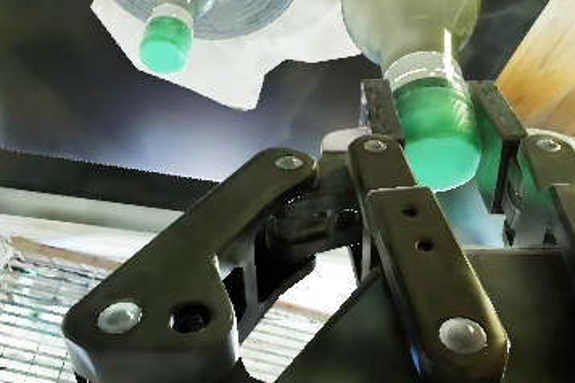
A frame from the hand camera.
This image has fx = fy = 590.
Query: Which direction, left or right, aligns the end effector with the bottle at (384, 0)?
Result: Hmm, left.
Query: How far ahead, along the approach direction, is the bottle at (384, 0) from the gripper fingers? I need it in mm.
Result: About 25 mm.
Query: I'm the arm. In my wrist camera, how far is the bottle at (384, 0) above or below where I'm pointing? I need it in mm.
Result: Estimate: 25 mm up.
